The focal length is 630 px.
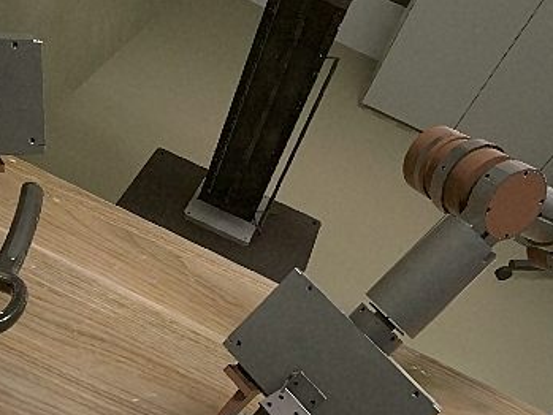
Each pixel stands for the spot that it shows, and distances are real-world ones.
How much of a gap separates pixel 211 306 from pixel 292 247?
86.5 centimetres

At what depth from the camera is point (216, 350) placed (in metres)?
0.649

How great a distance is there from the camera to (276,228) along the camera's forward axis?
157.7 cm

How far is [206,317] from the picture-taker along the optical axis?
2.219ft

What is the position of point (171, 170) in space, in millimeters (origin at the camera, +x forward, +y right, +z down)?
(1600, -267, -92)

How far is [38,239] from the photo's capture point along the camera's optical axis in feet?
2.205

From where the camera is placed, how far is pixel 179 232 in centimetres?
145.5

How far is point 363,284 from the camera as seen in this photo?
2101 mm

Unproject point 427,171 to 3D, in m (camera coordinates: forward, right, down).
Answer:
(0.512, 0.116, -0.026)

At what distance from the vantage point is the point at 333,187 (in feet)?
7.949

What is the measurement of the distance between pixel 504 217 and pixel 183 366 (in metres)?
0.334

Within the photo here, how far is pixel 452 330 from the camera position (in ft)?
6.857

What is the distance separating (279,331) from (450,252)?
134mm

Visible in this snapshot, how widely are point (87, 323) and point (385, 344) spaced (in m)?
0.315

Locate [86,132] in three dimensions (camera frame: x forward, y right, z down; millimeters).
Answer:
(2169, -658, -257)

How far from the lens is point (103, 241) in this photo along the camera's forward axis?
0.703 meters
